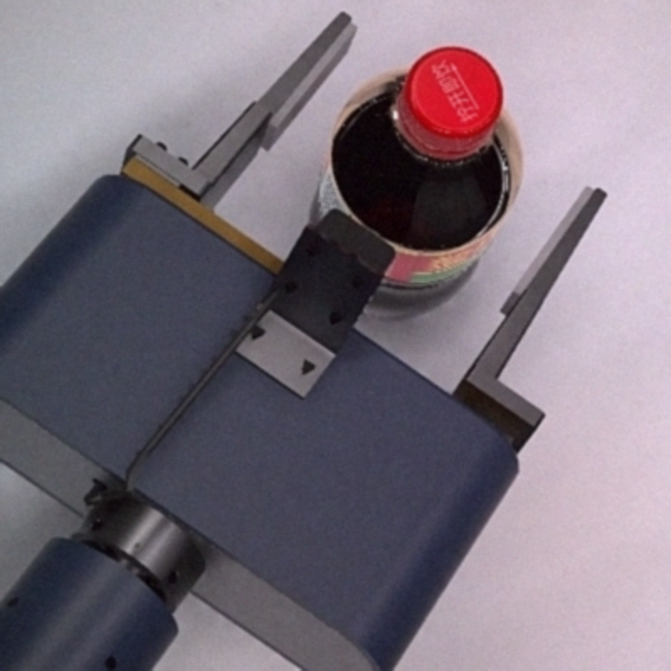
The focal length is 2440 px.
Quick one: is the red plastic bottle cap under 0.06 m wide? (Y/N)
Y
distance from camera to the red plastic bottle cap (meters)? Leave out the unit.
0.722
